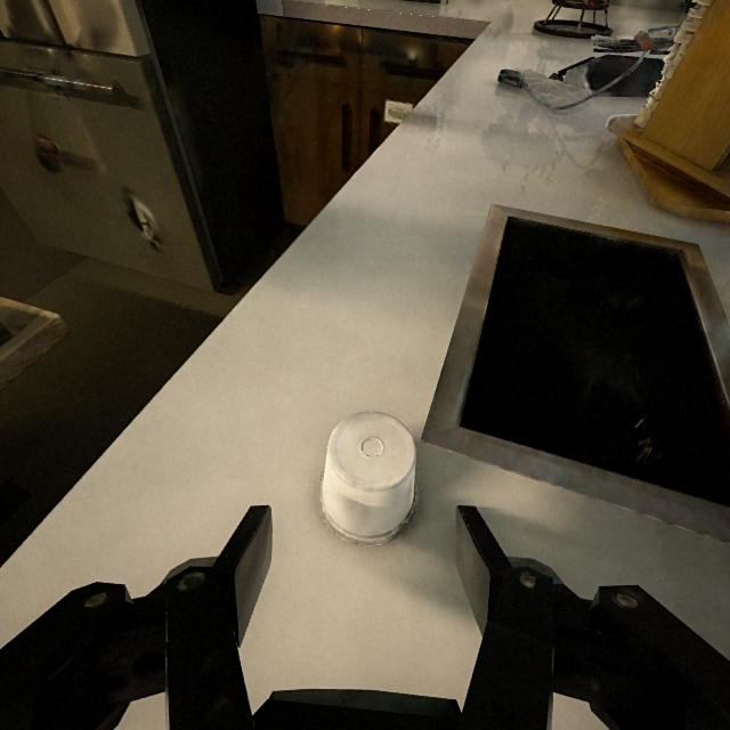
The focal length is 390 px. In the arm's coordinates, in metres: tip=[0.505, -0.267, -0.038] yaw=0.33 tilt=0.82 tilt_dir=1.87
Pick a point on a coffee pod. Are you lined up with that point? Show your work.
Coffee pod: pixel (368, 467)
Going straight down, the gripper lands at: (359, 558)
Error right in the picture ≈ 0.002 m
Error up in the picture ≈ 0.021 m
Picture right, in the arm's axes = (cos(yaw), sin(yaw)) = (cos(0.33), sin(0.33)) = (0.946, 0.324)
Picture up, in the arm's axes = (-sin(yaw), cos(yaw)) = (-0.324, 0.946)
Move = error right × picture right + error up × picture up = 0.002 × (0.946, 0.324) + 0.021 × (-0.324, 0.946) = (-0.005, 0.021) m
Goal = tip + move = (0.505, -0.267) + (-0.005, 0.021) = (0.500, -0.246) m
Distance to move = √((-0.005)² + 0.021²) = 0.022 m
Lined up (within 0.02 m)? 0.022 ≥ 0.02, so no
